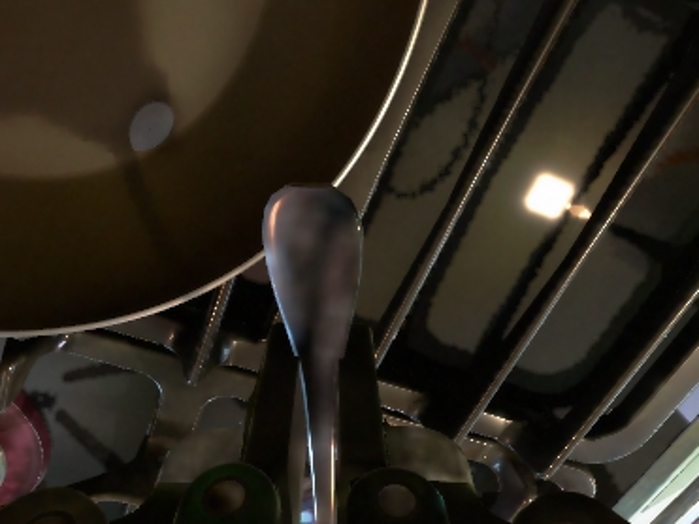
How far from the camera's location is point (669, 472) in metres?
0.327

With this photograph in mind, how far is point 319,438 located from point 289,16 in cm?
11.4

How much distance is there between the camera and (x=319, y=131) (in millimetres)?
153

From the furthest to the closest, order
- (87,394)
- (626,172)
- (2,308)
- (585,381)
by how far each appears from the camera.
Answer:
(585,381) → (87,394) → (626,172) → (2,308)

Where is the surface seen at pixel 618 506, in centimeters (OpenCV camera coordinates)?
(17.2, 15.6, 34.3)

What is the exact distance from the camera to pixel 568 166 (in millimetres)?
240

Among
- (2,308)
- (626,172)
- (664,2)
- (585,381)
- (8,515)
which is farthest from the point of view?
(585,381)

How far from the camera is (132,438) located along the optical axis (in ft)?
0.939

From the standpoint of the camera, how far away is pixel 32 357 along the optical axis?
21.0 centimetres

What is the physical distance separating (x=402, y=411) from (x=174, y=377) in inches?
4.17

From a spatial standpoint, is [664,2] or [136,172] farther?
[664,2]

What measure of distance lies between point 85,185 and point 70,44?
3.9 centimetres

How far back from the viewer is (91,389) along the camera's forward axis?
270 millimetres

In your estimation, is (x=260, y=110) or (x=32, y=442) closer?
(x=260, y=110)

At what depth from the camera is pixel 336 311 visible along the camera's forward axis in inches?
3.41

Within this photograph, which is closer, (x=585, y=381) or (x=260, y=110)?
(x=260, y=110)

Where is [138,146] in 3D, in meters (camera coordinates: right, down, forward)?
(-0.062, -0.034, 0.163)

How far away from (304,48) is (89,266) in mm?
87

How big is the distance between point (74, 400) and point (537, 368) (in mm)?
240

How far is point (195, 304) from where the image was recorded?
0.834 ft

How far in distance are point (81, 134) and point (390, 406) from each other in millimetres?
170

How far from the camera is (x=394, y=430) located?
80 mm

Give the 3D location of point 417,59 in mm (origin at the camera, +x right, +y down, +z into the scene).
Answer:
(23, -67, 189)
